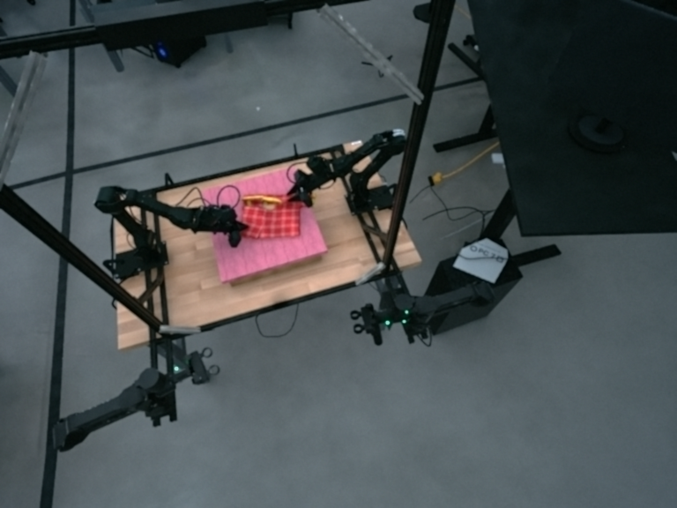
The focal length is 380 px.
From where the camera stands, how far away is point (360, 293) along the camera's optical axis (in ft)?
8.141

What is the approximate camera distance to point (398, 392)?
7.093 ft

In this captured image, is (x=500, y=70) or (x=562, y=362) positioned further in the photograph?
(x=562, y=362)

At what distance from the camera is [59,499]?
1901 millimetres

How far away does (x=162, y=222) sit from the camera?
1684 mm

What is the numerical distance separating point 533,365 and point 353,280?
141.8 cm

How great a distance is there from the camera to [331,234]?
165.2 cm

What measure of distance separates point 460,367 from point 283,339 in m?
1.078

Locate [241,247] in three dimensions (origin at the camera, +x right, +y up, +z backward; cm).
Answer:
(-38.5, 2.6, -150.1)

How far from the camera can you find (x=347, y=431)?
2059mm

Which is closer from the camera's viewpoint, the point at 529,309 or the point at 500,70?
the point at 500,70

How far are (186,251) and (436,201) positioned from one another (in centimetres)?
192.6

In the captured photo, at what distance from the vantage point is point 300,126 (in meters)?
3.296

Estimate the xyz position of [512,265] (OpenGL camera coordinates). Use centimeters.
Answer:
(90.5, -6.2, -195.7)

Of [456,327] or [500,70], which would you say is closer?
[500,70]

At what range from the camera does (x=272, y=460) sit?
1.988 m

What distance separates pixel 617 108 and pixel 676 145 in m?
0.271
